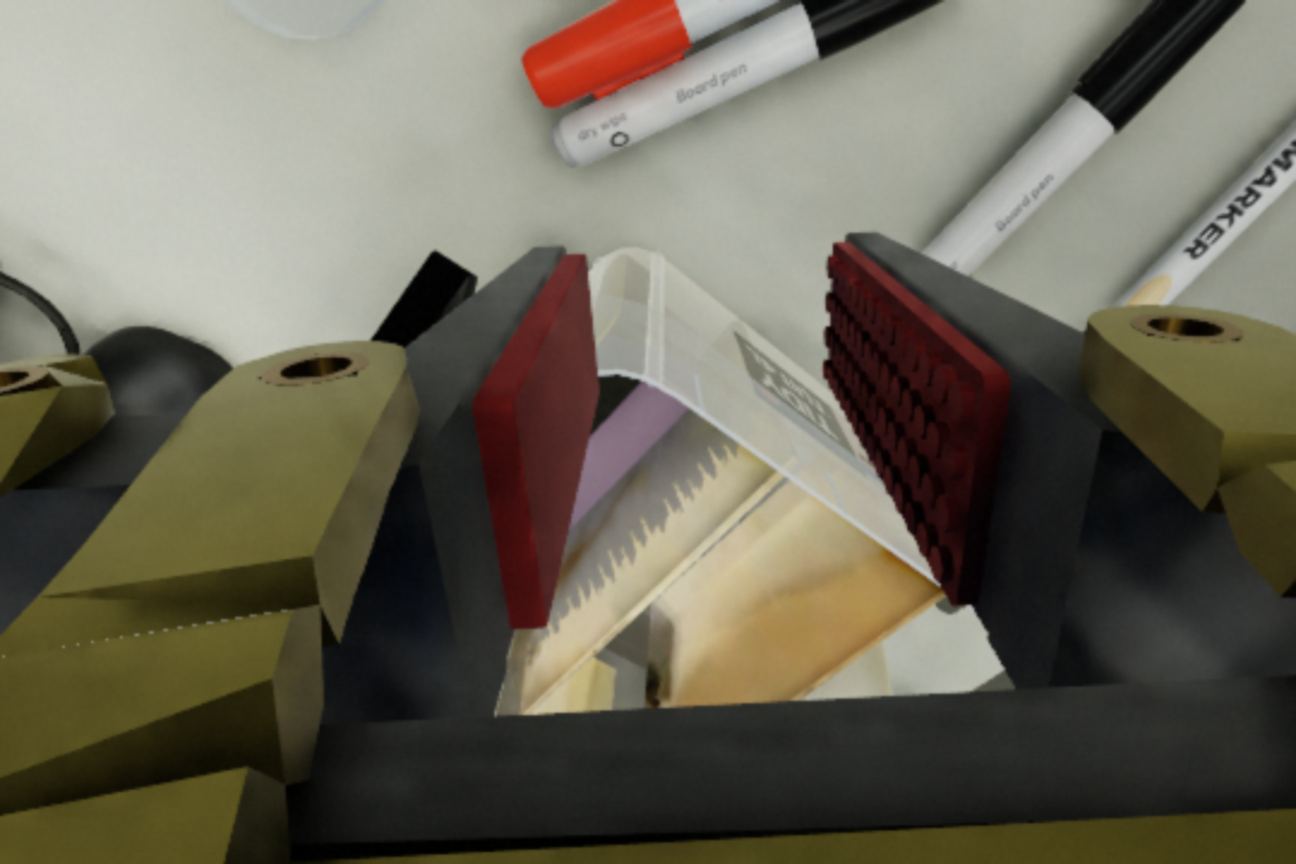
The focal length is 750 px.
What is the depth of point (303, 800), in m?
0.023
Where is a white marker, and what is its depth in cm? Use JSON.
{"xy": [781, 49], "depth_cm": 22.2}
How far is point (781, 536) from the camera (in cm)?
31.4
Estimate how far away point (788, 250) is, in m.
0.276
